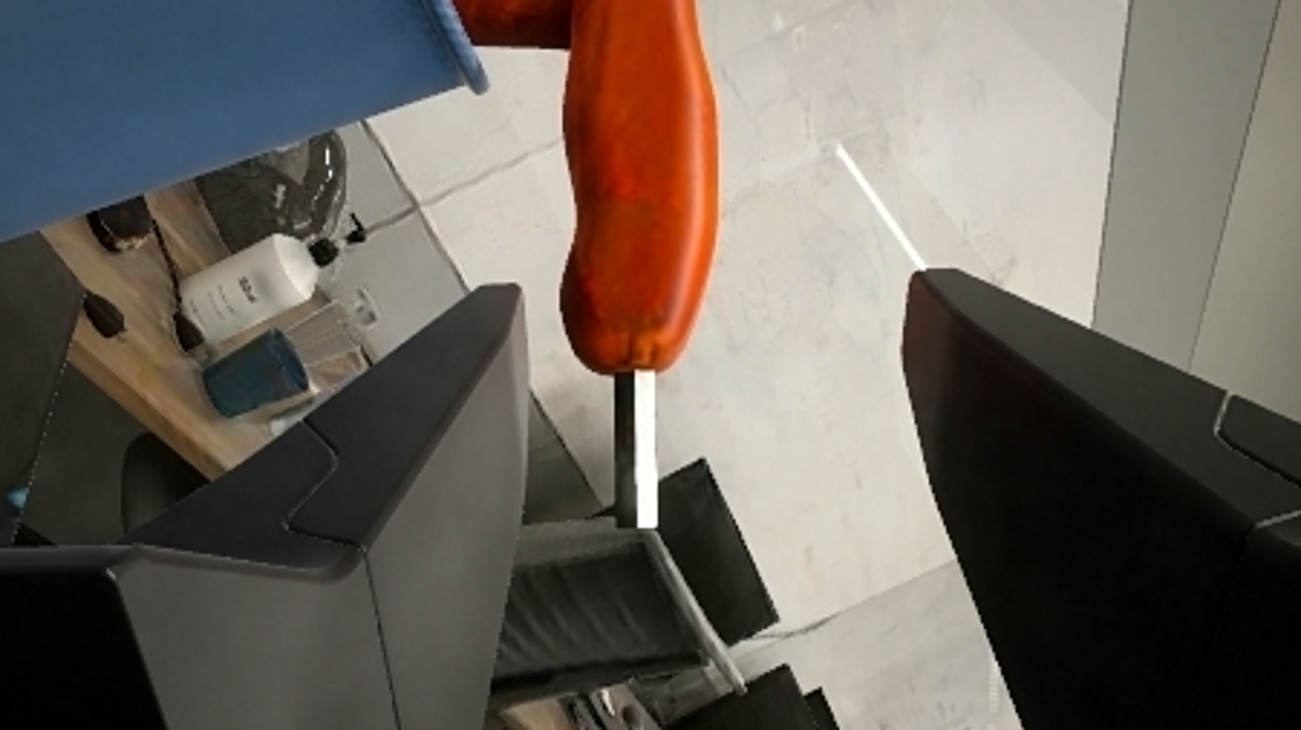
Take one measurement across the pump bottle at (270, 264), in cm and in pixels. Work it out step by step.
Physical size ≈ 7.1 cm
Edges: (259, 241), (291, 305)
Size in pixels = sqrt((291 - 259)^2 + (305 - 241)^2) = 72 px
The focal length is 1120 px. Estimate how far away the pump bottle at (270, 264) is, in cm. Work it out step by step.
Distance from the camera = focal length * physical size / size in pixels = 1120 * 7.1 / 72 = 110.4 cm
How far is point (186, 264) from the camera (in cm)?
120.7
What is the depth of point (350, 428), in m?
0.076
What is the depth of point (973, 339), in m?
0.089
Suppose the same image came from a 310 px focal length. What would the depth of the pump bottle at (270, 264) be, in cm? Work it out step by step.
Distance from the camera = focal length * physical size / size in pixels = 310 * 7.1 / 72 = 30.6 cm
